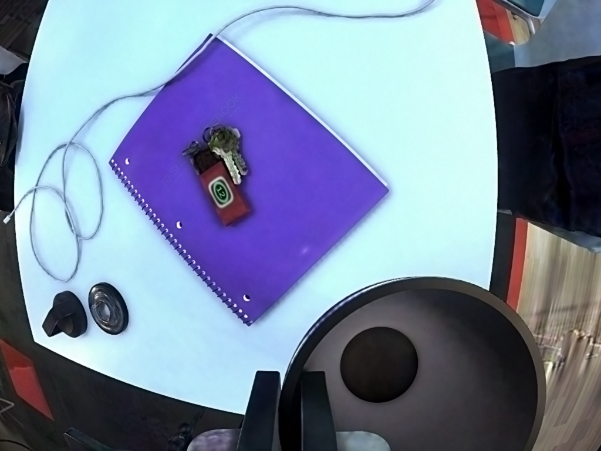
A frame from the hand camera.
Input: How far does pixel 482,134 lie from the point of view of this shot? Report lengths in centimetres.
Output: 26 cm.
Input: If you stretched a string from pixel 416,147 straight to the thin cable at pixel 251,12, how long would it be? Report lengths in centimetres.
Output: 23 cm.
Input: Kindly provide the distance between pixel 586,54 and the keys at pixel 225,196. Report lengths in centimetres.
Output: 60 cm.
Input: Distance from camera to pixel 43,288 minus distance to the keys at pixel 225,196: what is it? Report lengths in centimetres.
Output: 10 cm.
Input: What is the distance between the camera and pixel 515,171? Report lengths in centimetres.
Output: 38 cm.
